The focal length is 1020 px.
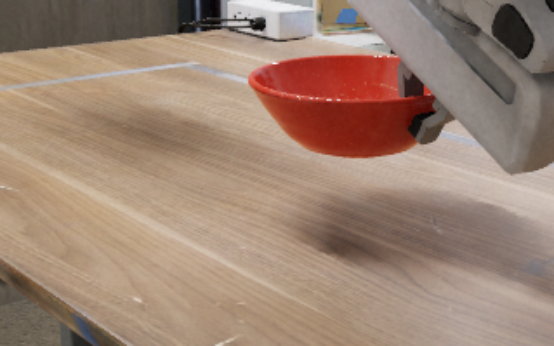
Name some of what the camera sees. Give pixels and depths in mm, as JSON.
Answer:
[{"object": "red bowl", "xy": [351, 93], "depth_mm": 825}]

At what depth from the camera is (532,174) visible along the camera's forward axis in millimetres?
891

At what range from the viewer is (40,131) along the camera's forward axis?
1.059 meters

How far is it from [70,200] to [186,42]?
2.420ft

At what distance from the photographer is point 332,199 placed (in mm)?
838

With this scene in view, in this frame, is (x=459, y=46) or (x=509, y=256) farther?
(x=509, y=256)

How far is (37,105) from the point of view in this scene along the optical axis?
1.169m

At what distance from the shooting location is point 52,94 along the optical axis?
47.96 inches

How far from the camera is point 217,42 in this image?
155.2 cm

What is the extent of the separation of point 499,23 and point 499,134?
0.248 ft

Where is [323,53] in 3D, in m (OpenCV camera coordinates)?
(0.067, -0.172, 1.467)

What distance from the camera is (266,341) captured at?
59.6 cm

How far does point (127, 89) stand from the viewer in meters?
1.242

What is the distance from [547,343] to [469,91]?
0.537 ft

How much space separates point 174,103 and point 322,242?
469 mm

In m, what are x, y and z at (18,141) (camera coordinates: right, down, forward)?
(-0.245, -0.031, 1.022)
